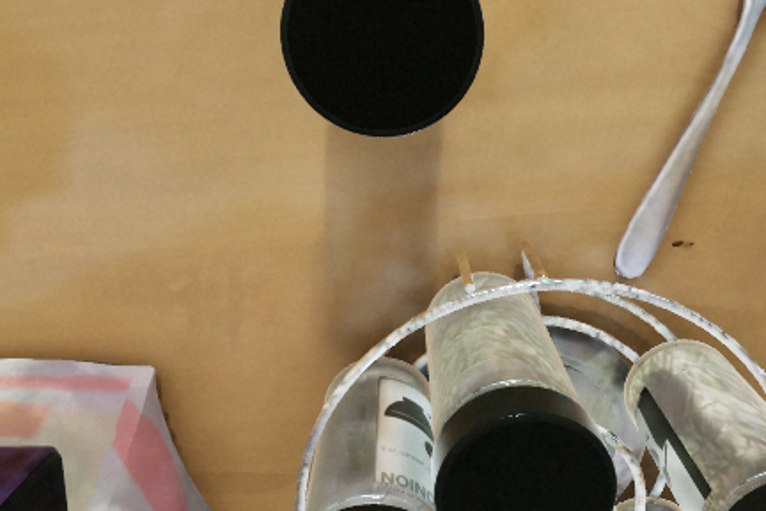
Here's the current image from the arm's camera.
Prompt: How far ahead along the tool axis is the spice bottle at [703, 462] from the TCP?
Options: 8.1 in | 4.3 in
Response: 4.3 in

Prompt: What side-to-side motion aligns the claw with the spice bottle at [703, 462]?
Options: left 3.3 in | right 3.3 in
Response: right 3.3 in

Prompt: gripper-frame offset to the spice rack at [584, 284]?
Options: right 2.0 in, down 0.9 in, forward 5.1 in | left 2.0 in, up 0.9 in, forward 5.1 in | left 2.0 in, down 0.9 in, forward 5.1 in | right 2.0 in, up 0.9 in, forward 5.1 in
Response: right 2.0 in, down 0.9 in, forward 5.1 in

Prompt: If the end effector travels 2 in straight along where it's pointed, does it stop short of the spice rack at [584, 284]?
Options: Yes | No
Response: Yes

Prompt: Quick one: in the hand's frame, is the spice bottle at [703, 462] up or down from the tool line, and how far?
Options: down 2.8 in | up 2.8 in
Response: down 2.8 in

